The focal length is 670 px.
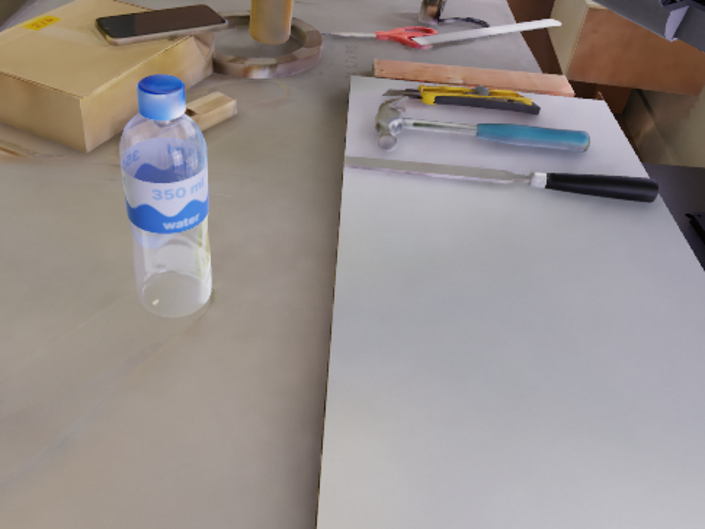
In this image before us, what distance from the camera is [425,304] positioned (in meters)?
0.584

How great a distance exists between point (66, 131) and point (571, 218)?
21.96 inches

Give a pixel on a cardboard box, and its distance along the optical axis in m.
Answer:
(93,96), 0.719 m

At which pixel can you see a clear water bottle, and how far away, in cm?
[167, 272], 52.5 cm

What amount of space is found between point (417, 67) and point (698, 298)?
0.505 metres

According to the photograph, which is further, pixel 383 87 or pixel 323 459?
pixel 383 87

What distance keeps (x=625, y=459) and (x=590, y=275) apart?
198 mm

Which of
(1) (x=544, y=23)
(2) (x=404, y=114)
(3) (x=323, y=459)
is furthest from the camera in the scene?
(1) (x=544, y=23)

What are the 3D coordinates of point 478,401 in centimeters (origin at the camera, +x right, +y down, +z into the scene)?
(9.1, 10.0, 51.1)

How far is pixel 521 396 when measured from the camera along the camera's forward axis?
1.709 feet

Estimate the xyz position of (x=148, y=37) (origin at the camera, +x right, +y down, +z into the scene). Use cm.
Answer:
(-25.8, -28.9, 82.1)

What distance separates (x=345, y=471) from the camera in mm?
452

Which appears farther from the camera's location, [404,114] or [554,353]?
[404,114]

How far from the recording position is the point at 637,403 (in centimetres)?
53.1

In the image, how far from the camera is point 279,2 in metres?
0.934

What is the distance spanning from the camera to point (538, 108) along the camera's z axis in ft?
2.847

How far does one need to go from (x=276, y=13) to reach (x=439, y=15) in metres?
0.327

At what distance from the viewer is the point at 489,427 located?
49.5 cm

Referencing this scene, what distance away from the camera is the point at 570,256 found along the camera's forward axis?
659 millimetres
